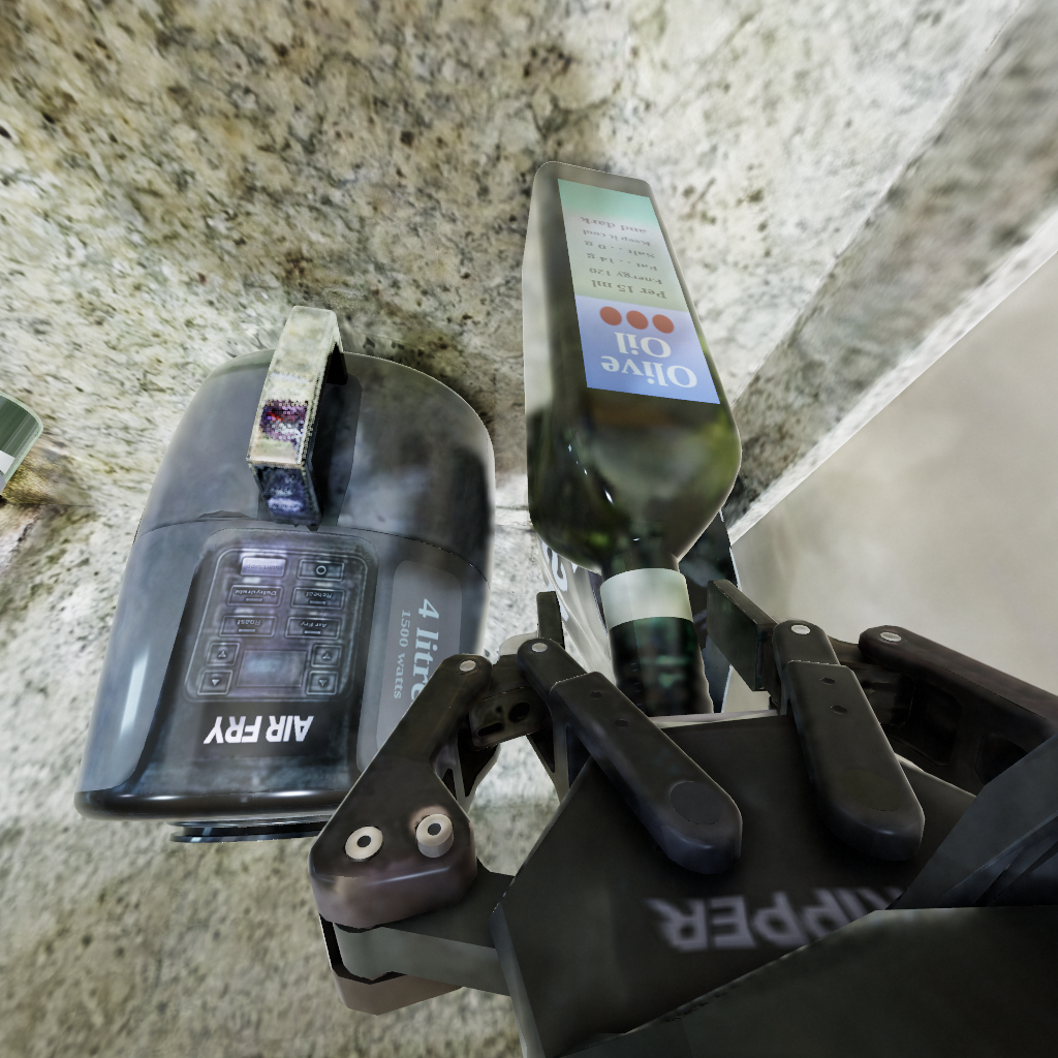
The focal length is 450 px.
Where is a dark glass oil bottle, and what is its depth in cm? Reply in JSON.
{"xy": [599, 449], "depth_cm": 15.5}
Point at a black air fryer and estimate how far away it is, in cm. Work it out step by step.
Location: (329, 574)
Opposite edges: (246, 842), (367, 355)
Apparent size = √((367 - 246)² + (842 - 355)²) = 502 px
Real size ≈ 32.6 cm
Distance from the camera = focal length × real size / apparent size = 450 × 32.6 / 502 = 29.2 cm
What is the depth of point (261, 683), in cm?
24.2
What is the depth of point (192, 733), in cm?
22.9
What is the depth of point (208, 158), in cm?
25.8
